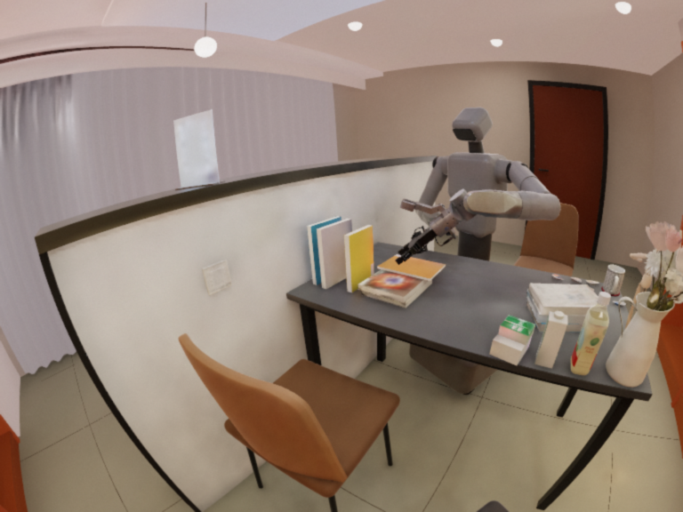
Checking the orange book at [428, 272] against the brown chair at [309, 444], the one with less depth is the brown chair.
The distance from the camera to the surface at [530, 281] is 1018 mm.
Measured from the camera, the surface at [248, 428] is 582 mm away.
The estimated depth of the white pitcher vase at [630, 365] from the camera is 438 mm.
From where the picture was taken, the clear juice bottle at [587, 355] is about 506 mm away.
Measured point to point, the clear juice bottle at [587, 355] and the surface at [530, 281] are 555 mm apart.
